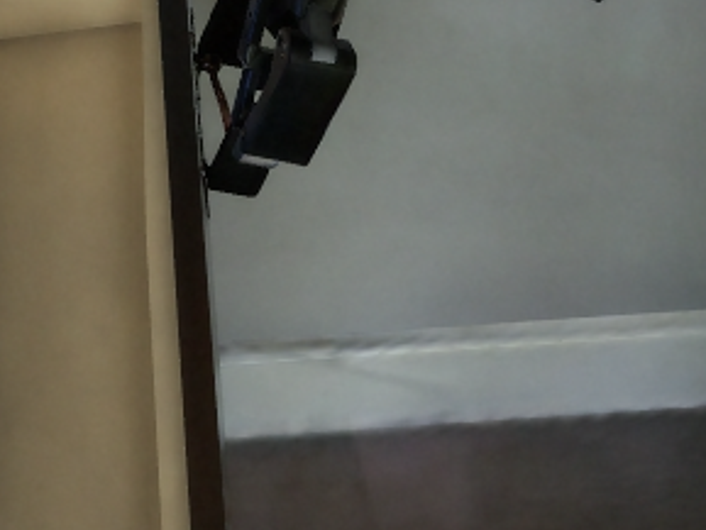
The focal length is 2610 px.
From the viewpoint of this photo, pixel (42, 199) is 109 centimeters away.
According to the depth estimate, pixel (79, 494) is 98 centimeters from the camera.
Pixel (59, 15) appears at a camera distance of 115 centimeters.
